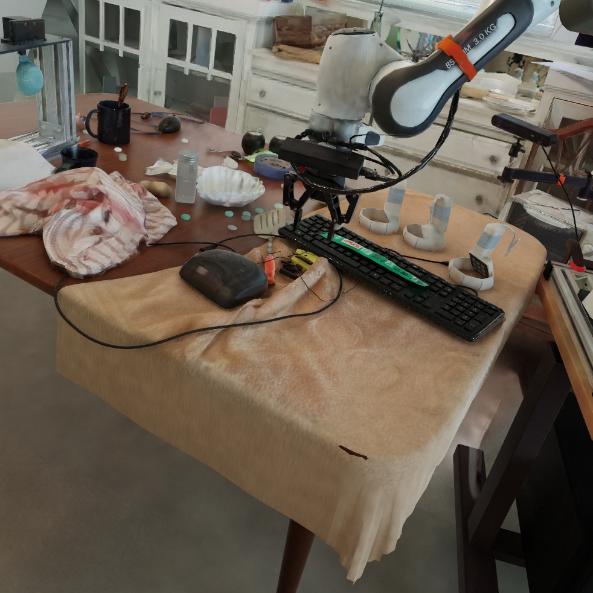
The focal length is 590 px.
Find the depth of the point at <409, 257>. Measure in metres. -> roughly 1.24 m
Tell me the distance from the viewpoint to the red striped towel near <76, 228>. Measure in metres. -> roughly 1.03 m
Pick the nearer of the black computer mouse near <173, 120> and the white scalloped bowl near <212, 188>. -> the white scalloped bowl
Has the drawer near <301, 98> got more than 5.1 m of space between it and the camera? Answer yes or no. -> no
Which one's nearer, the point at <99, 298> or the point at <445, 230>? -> the point at <99, 298>
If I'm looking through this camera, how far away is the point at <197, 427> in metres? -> roughly 0.86 m
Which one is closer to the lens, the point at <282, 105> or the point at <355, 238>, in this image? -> the point at <355, 238>
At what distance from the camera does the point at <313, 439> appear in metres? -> roughly 0.75 m
